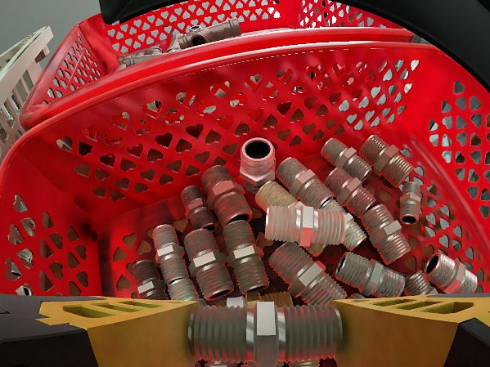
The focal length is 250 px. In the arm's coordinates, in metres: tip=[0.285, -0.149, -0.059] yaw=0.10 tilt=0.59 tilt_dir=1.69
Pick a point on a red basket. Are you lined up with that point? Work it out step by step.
Red basket: at (28, 174)
Spot straight below the gripper: (263, 321)
Error right in the image ≈ -0.141 m
Error up in the image ≈ 0.059 m
Image right, in the arm's axes = (cos(yaw), sin(yaw)) = (cos(0.10), sin(0.10)) = (0.995, 0.100)
Image up, in the arm's axes = (-sin(yaw), cos(yaw)) = (-0.100, 0.995)
Move = error right · image right + error up · image up = -0.141 · (0.995, 0.100) + 0.059 · (-0.100, 0.995) = (-0.146, 0.045) m
New position = tip + move = (0.285, -0.149) + (-0.146, 0.045) = (0.139, -0.104) m
Length of the move = √((-0.146)² + 0.045²) = 0.153 m
Lined up (within 0.02 m)? 0.153 ≥ 0.02, so no
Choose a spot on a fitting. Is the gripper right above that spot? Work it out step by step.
Fitting: at (170, 270)
Spot straight below the gripper: (263, 321)
Error right in the image ≈ -0.055 m
Error up in the image ≈ 0.027 m
Image right, in the arm's axes = (cos(yaw), sin(yaw)) = (cos(0.10), sin(0.10)) = (0.995, 0.100)
Image up, in the arm's axes = (-sin(yaw), cos(yaw)) = (-0.100, 0.995)
Move = error right · image right + error up · image up = -0.055 · (0.995, 0.100) + 0.027 · (-0.100, 0.995) = (-0.057, 0.021) m
New position = tip + move = (0.285, -0.149) + (-0.057, 0.021) = (0.228, -0.128) m
Length of the move = √((-0.057)² + 0.021²) = 0.061 m
Lined up (within 0.02 m)? 0.061 ≥ 0.02, so no
